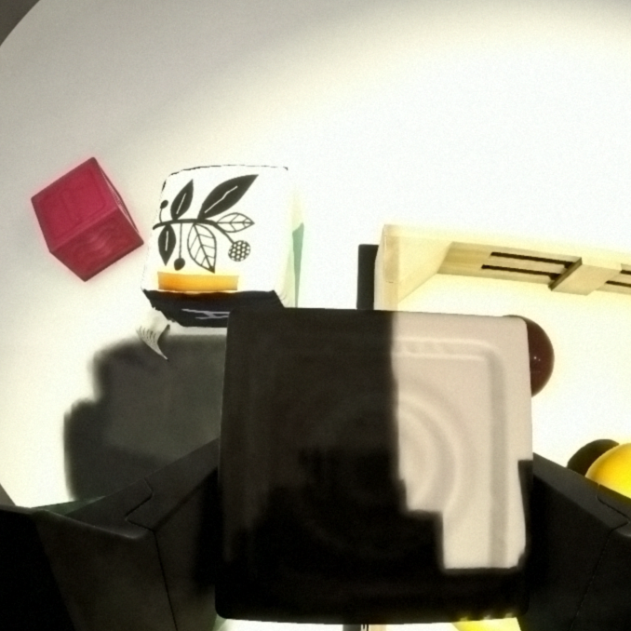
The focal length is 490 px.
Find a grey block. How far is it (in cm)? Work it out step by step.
Position in the image: (378, 430)
Edge pixels: (218, 463), (533, 471)
Apparent size = √((533 - 218)² + (471 - 463)²) = 315 px
Real size ≈ 5.2 cm
Distance = focal length · real size / apparent size = 490 · 5.2 / 315 = 8.1 cm
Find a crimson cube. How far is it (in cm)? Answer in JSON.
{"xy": [80, 196], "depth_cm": 27.3}
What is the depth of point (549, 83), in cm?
35.8
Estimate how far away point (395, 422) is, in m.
0.08
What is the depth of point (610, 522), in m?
0.06
